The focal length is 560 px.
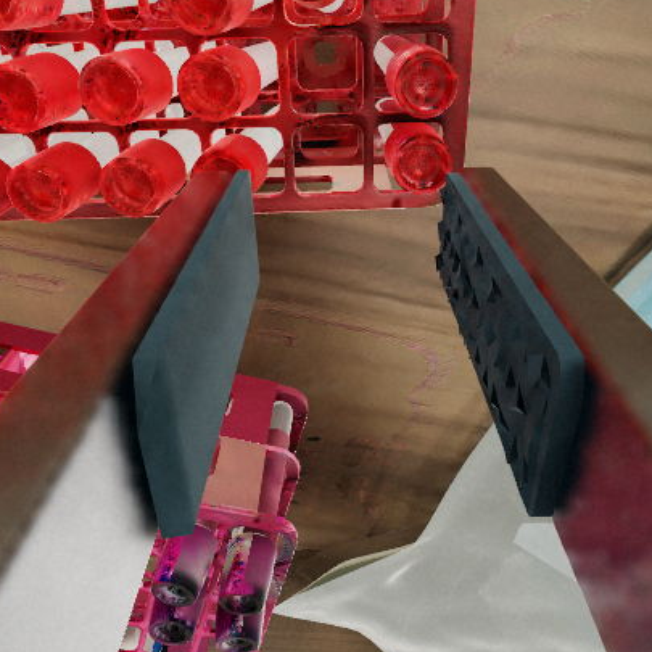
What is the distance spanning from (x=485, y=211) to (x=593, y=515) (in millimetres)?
41

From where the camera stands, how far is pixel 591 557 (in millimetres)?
45

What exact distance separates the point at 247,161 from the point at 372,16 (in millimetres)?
43

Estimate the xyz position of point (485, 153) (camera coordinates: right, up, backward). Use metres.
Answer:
(0.060, 0.066, -0.203)

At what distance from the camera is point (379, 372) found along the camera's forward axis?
253mm

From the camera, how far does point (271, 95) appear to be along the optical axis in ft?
0.523

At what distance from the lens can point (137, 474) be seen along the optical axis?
0.161 ft

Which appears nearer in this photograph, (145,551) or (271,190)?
(145,551)

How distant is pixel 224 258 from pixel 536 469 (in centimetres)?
4.2

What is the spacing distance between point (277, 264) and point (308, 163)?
0.064 m

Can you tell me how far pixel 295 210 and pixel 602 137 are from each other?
0.434ft

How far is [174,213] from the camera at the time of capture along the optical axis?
73 mm

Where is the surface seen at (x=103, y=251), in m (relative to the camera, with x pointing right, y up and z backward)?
(-0.087, 0.031, -0.223)

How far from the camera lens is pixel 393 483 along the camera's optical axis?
28.6 centimetres

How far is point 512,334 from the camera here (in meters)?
0.054

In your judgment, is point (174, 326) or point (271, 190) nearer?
point (174, 326)

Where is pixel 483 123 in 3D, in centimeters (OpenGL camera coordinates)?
(5.8, 7.5, -19.8)

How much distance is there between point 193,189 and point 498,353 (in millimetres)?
49

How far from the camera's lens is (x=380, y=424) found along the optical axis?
268 millimetres

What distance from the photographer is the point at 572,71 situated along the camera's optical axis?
189 mm
